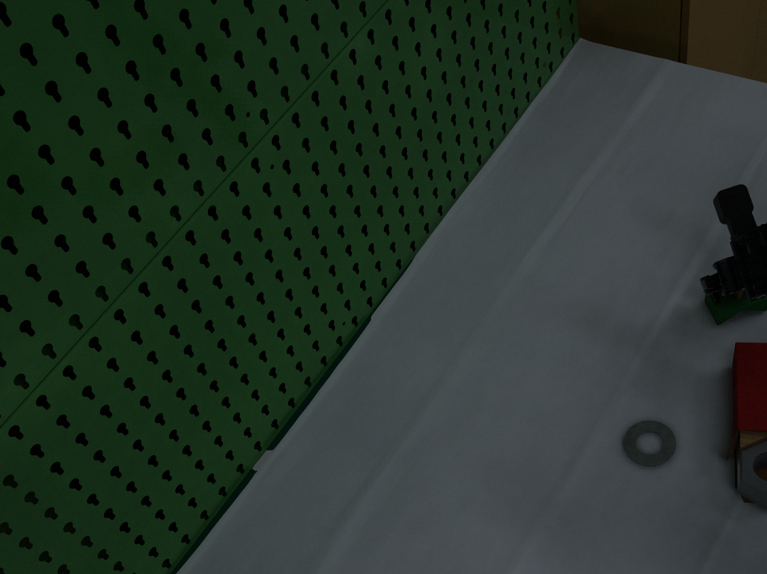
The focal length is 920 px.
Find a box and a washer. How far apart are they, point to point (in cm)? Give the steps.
Box: pixel (762, 385), depth ≈ 143.8 cm
Washer: pixel (632, 437), depth ≈ 150.3 cm
Difference across the image ≈ 20.7 cm
Depth difference = 150.3 − 143.8 = 6.5 cm
Total distance = √(difference across the image² + depth difference²) = √(20.7² + 6.5²) = 21.7 cm
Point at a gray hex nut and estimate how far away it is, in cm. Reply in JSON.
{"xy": [751, 458], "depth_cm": 139.4}
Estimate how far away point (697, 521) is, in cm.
141.3
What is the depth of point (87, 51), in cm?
104.0
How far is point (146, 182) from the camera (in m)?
1.18
